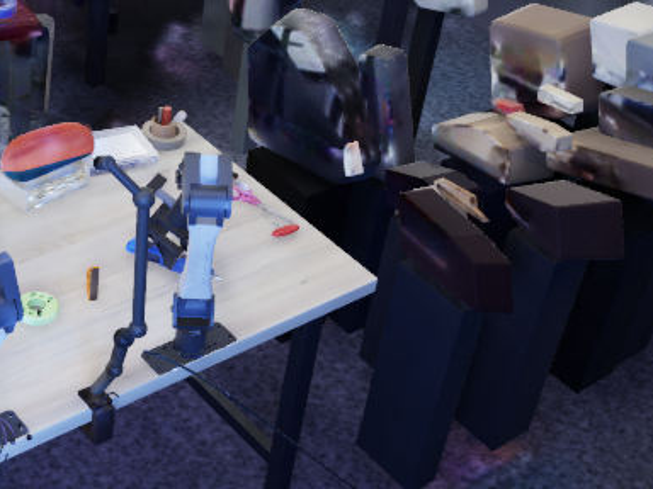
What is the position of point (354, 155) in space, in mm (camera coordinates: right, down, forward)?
(75, -238, 3384)

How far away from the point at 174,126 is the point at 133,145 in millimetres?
119

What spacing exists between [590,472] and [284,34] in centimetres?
154.5

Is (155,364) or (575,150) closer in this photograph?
(155,364)

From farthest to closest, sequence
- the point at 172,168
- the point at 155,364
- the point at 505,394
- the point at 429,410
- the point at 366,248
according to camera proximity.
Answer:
the point at 366,248, the point at 505,394, the point at 429,410, the point at 172,168, the point at 155,364

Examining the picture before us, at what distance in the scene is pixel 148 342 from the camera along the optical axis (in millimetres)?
2595

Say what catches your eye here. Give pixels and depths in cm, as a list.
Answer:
- lime green round disc [48,314]: 258.4 cm
- clear plastic organizer [80,179]: 297.1 cm
- pink scissors [242,185]: 307.4 cm

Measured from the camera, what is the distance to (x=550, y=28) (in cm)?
391.0

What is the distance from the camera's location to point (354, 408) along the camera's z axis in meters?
3.763

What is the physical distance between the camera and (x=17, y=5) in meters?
3.888

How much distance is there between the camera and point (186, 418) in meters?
3.622

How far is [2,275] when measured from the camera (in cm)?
203.0

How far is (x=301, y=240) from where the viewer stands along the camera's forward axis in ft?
9.697

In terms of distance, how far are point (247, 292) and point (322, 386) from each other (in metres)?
1.107

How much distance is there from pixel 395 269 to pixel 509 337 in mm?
400

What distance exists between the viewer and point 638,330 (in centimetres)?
406.1

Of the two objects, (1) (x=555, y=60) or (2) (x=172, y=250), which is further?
(1) (x=555, y=60)

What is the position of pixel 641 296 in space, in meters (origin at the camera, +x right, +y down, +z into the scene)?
(0.965, 0.159, 3.879)
